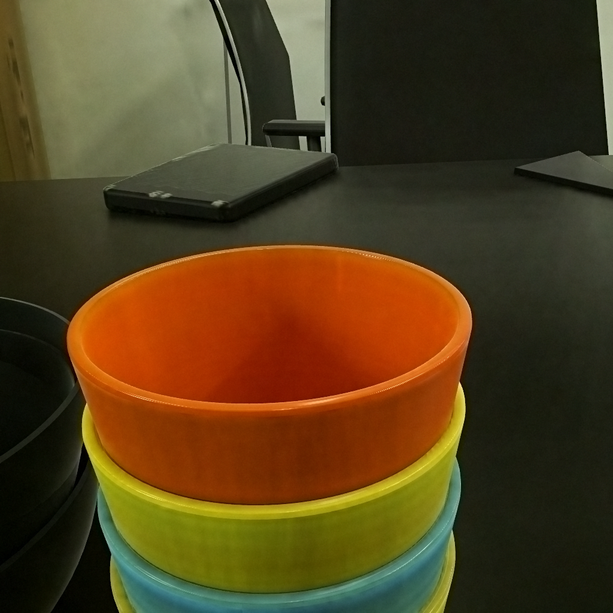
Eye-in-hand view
From the viewpoint of this photo, the dark flat triangular slab @ [563, 165] is 87.1 centimetres away.
The depth of the black flat case @ [250, 186] is 76.6 centimetres.
The range from the camera to the orange cup @ [256, 373] is 18.0 centimetres.
The range from the camera to the spot at pixel [219, 315] is 17.3 centimetres.
Measured from the camera, the spot at pixel [339, 581] is 12.2 centimetres away.
Weighing the spot at pixel [446, 44] against the yellow cup @ [214, 542] for camera distance, the nearer is the yellow cup @ [214, 542].
Ranking the spot at pixel [478, 117] and the spot at pixel [185, 500] by depth, the farther comes out as the spot at pixel [478, 117].
